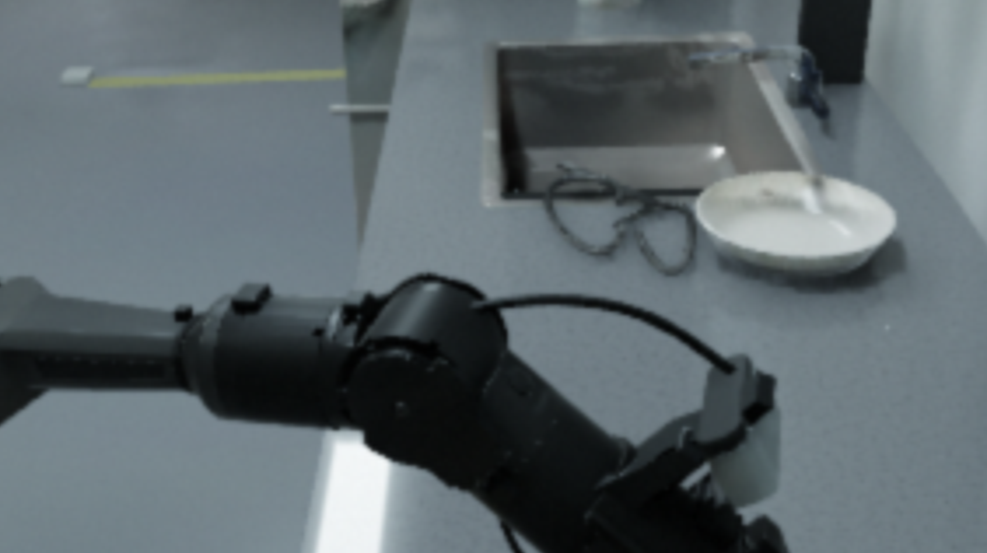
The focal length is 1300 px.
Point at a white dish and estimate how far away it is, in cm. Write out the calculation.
Location: (831, 211)
Opposite edges: (700, 224), (895, 224)
Span in the image = 895 - 700 = 195 px
Actual span ~ 19.4 cm
Distance = focal length * actual span / span in the image = 1300 * 19.4 / 195 = 129.3 cm
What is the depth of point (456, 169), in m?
1.588
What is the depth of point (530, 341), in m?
1.227
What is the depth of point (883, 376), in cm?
114.4
